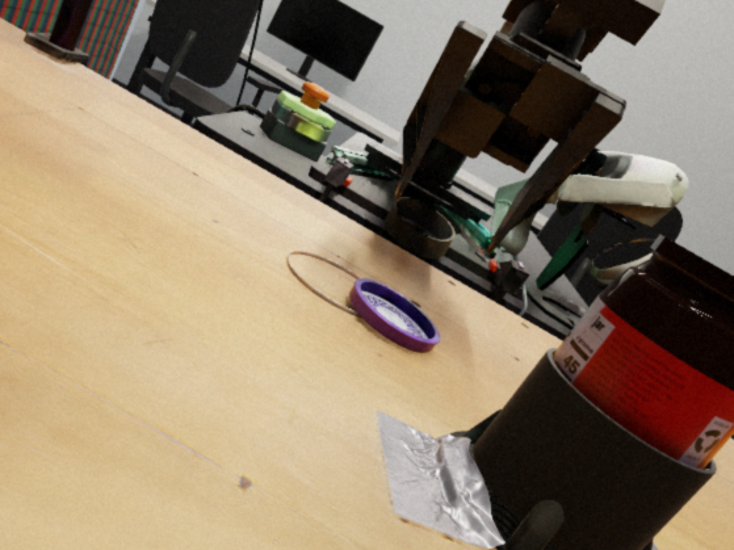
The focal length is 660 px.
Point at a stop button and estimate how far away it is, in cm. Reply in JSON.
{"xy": [296, 129], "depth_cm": 88.9}
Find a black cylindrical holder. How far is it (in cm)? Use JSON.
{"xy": [549, 474], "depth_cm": 26.2}
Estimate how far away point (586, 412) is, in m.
0.255
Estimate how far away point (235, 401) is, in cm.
25.9
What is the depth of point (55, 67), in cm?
58.3
